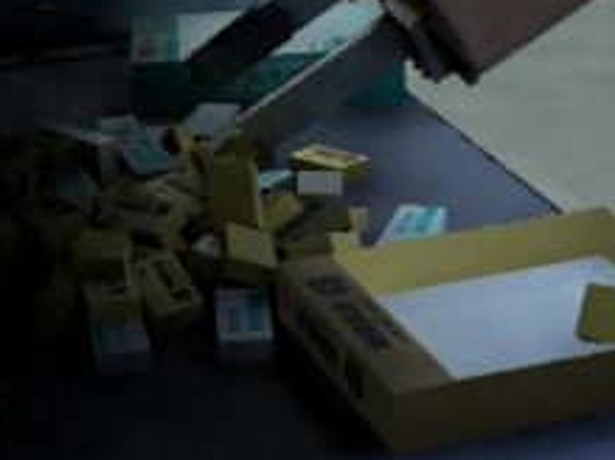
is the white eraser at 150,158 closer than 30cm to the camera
No
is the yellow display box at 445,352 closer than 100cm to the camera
Yes
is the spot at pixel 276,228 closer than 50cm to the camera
No
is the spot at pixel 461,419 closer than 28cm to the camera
No
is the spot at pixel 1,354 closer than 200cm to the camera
Yes
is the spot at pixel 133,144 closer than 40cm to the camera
No
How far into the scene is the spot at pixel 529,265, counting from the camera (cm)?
70
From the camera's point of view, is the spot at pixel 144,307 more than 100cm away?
No
